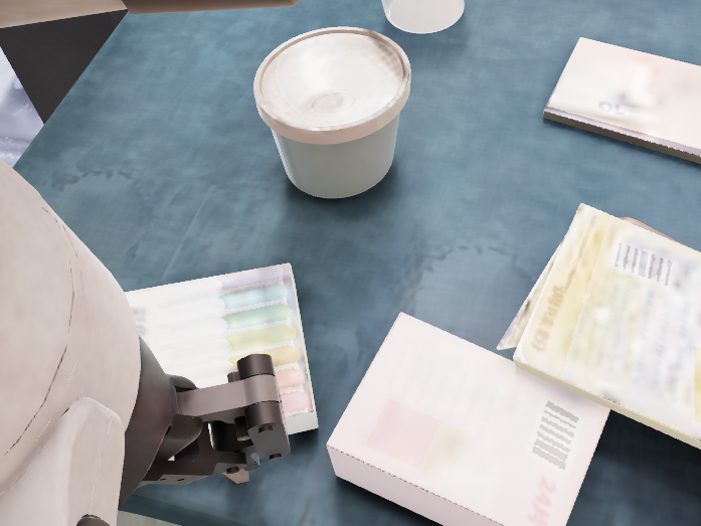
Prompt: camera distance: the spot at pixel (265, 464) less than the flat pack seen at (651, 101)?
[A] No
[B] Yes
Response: [B] Yes

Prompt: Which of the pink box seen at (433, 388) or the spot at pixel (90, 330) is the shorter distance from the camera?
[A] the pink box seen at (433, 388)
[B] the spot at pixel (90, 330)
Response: [B] the spot at pixel (90, 330)

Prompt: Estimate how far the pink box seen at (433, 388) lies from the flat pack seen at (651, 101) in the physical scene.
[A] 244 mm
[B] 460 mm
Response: [A] 244 mm

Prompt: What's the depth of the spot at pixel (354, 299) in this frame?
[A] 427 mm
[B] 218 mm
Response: [A] 427 mm

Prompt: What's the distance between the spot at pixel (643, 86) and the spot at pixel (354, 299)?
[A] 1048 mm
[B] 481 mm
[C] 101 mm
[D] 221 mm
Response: [D] 221 mm

